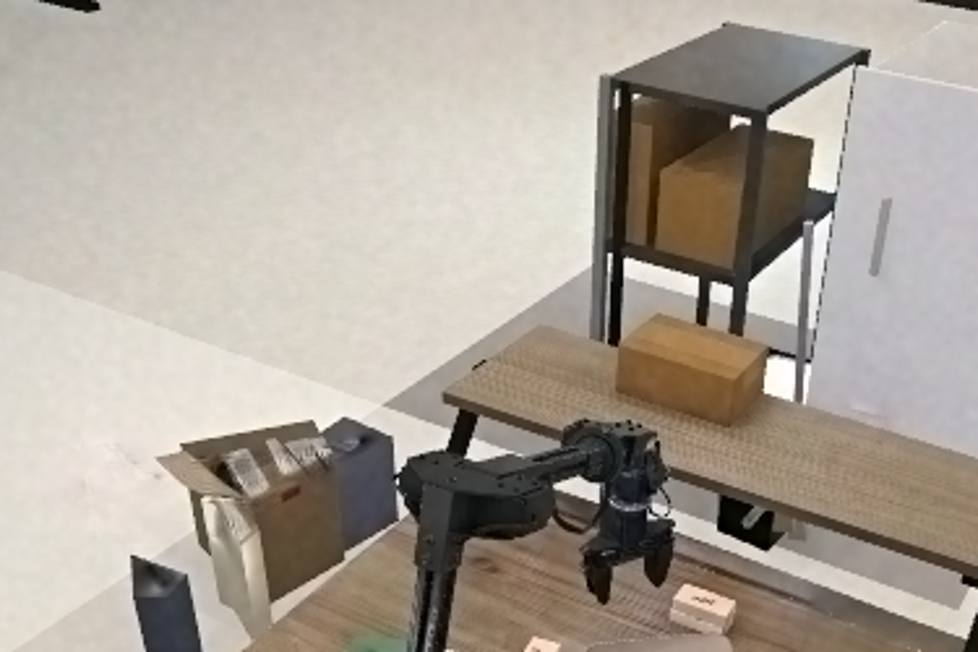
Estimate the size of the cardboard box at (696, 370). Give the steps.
Real size: about 17.7 cm
Endpoints: (618, 347), (763, 391)
Apparent size = sqrt((763 - 618)^2 + (391 - 347)^2) = 152 px
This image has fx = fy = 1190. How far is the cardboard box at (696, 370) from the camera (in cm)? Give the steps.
Depth = focal length * real size / apparent size = 1190 * 17.7 / 152 = 138.6 cm
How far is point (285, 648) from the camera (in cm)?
117.9
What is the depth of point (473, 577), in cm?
129.0
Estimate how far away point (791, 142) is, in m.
2.421
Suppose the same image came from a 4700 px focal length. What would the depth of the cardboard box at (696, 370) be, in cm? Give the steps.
Depth = focal length * real size / apparent size = 4700 * 17.7 / 152 = 547.3 cm
